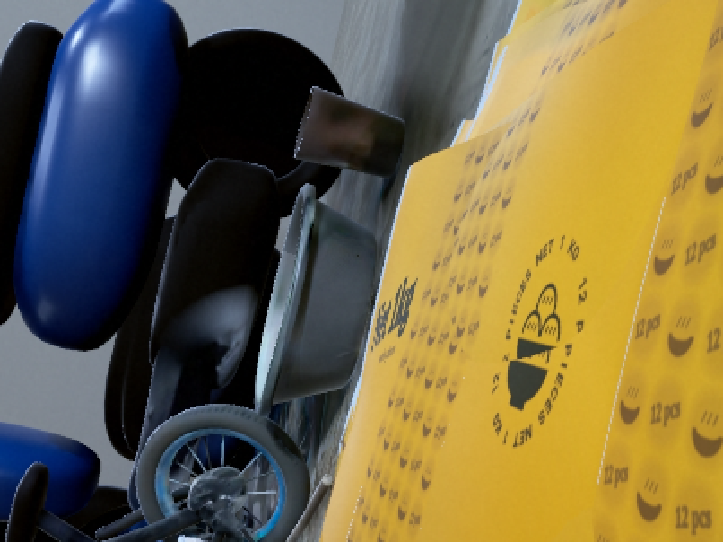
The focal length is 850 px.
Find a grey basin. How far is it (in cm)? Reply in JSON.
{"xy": [304, 313], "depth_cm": 129.9}
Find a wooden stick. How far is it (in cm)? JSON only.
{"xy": [296, 533], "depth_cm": 153.8}
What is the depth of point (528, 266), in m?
0.476
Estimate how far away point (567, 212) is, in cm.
43.8
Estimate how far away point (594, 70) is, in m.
0.453
